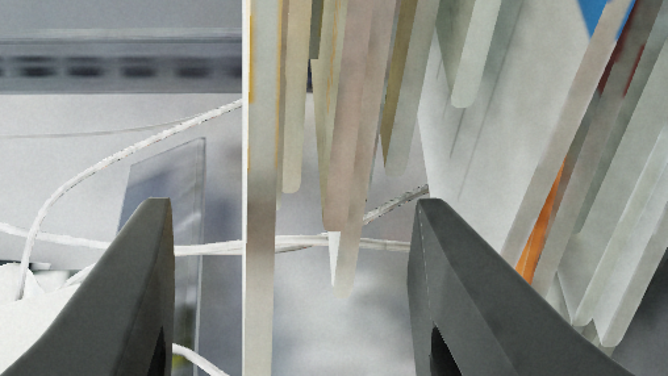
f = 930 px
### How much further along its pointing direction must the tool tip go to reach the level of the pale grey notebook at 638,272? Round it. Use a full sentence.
Counting only the direction the gripper points, the pale grey notebook at 638,272 is ahead of the jaw tips by 4 centimetres.

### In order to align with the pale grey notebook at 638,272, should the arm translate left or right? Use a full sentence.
Relative to the gripper, the pale grey notebook at 638,272 is on the right.

